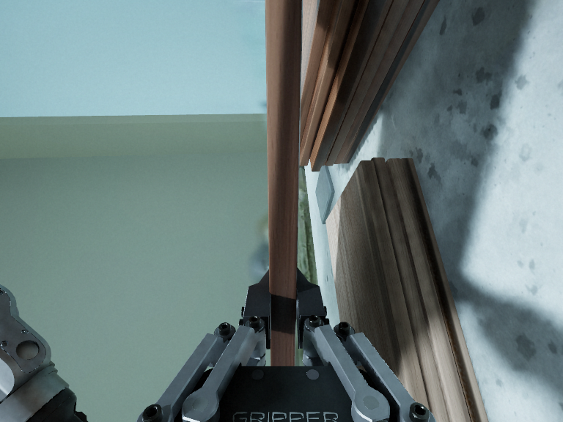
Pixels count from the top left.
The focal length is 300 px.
From where the camera stands, is the brown wooden board at (342, 20) or point (148, 413) closer? Tell me briefly. -> Point (148, 413).
Taking depth into account, what's the distance between the brown wooden board at (342, 20) and point (2, 365) (mm)? Tell me briefly. -> Close to 410 millimeters.
Estimate the camera's range to point (425, 306). (Unit: mm) Tell me briefly. -> 261 millimeters.
How far is point (243, 324) from where the picture was taken (mm)? Tell me briefly. -> Approximately 148 millimeters.
Say the depth of point (2, 365). (Unit: mm) Tell me briefly. -> Roughly 240 millimeters from the viewpoint.
Determine whether point (220, 329) is positioned farther from the camera than point (344, 32). -> no
Tell me the distance between the camera and point (402, 229). (Unit: mm) Tell me briefly. -> About 293 millimeters.
